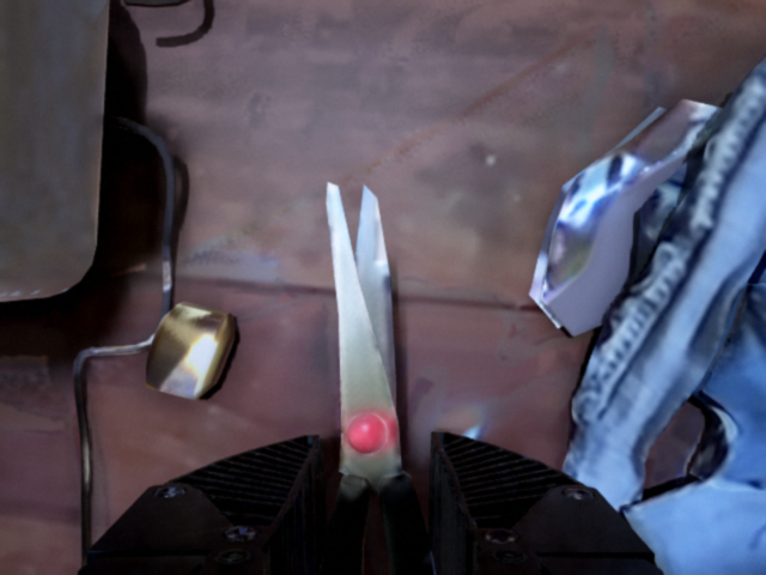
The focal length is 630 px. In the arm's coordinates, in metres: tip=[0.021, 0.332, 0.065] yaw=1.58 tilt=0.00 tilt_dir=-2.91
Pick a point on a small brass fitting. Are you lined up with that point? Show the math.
Small brass fitting: at (182, 339)
Going straight down, the gripper lands at: (379, 423)
Gap right in the picture ~ -0.066 m
Gap up in the picture ~ 0.032 m
Picture right, in the arm's axes = (cos(yaw), sin(yaw)) = (cos(1.58), sin(1.58)) = (-0.009, 1.000)
Picture up, in the arm's axes = (-sin(yaw), cos(yaw)) = (-1.000, -0.009)
Move = gap right * picture right + gap up * picture up = -0.066 * (-0.009, 1.000) + 0.032 * (-1.000, -0.009) = (-0.031, -0.066) m
Target = tip + move = (0.021, 0.332) + (-0.031, -0.066) = (-0.010, 0.266) m
Distance to move = sqrt((-0.031)**2 + (-0.066)**2) = 0.073 m
Lined up (within 0.02 m)? 0.073 >= 0.02, so no
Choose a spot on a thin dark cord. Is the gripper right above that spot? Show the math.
Thin dark cord: at (84, 471)
Going straight down, the gripper lands at: (379, 423)
Gap right in the picture ~ -0.105 m
Gap up in the picture ~ -0.016 m
Picture right, in the arm's axes = (cos(yaw), sin(yaw)) = (cos(1.58), sin(1.58)) = (-0.009, 1.000)
Picture up, in the arm's axes = (-sin(yaw), cos(yaw)) = (-1.000, -0.009)
Move = gap right * picture right + gap up * picture up = -0.105 * (-0.009, 1.000) + (-0.016) * (-1.000, -0.009) = (0.017, -0.105) m
Target = tip + move = (0.021, 0.332) + (0.017, -0.105) = (0.038, 0.227) m
Distance to move = sqrt(0.017**2 + (-0.105)**2) = 0.106 m
Lined up (within 0.02 m)? 0.106 >= 0.02, so no
